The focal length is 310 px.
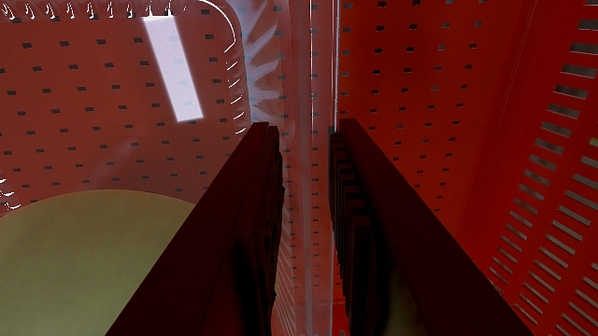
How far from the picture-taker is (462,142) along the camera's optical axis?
0.134 metres

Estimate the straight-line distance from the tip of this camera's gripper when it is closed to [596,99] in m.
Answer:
0.101

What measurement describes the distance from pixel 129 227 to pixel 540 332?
0.560ft

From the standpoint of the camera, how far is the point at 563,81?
4.33 inches

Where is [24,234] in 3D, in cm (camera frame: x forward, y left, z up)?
(7.0, 6.2, -1.5)

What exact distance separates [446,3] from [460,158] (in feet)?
0.209

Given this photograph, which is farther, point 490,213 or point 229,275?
point 490,213

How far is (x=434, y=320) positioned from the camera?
23 millimetres

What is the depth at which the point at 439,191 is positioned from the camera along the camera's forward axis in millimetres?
146

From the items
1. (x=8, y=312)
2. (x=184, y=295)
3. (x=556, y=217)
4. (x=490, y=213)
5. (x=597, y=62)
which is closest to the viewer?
(x=184, y=295)

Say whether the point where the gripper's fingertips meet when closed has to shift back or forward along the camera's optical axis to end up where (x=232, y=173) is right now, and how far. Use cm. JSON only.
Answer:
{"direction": "back", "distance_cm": 3.0}

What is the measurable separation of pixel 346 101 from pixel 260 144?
6.9cm

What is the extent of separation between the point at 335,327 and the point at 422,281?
16.8 cm

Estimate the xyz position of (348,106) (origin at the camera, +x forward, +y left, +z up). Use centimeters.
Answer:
(12.2, -1.9, 2.4)

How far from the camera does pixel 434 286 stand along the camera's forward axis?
0.086ft

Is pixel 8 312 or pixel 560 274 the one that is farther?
pixel 560 274

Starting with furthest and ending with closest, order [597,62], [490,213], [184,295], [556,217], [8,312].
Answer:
[490,213] → [556,217] → [597,62] → [8,312] → [184,295]

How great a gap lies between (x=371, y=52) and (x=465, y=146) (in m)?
0.061

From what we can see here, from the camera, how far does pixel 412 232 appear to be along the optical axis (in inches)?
1.29

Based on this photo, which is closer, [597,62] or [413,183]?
[597,62]

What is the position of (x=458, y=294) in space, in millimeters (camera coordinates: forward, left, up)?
(25, -13, -10)

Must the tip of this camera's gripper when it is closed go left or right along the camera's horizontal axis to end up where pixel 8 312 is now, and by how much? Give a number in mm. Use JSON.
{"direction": "left", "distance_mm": 60}

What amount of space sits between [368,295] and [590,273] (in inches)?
4.90

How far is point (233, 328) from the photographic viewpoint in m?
0.033

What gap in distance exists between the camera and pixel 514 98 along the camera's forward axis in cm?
12.8

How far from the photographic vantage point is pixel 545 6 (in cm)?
11.1

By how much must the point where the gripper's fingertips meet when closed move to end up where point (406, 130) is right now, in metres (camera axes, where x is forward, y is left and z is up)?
(0.051, -0.043, 0.015)
